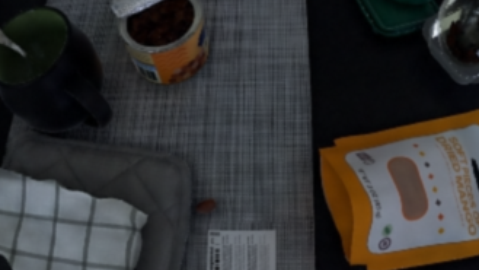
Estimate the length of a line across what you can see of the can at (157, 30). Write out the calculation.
Physical span ~ 8.2 cm
Edges: (126, 45), (202, 9)
Apparent span = sqrt((202 - 126)**2 + (45 - 9)**2) = 84 px
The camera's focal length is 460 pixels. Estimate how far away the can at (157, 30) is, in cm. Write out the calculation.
Depth = focal length * physical span / apparent span = 460 * 8.2 / 84 = 44.9 cm
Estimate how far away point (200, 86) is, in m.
0.471
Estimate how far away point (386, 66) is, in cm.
48.5
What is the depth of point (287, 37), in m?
0.497
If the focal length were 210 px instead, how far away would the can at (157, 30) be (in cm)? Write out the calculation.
Depth = focal length * physical span / apparent span = 210 * 8.2 / 84 = 20.5 cm
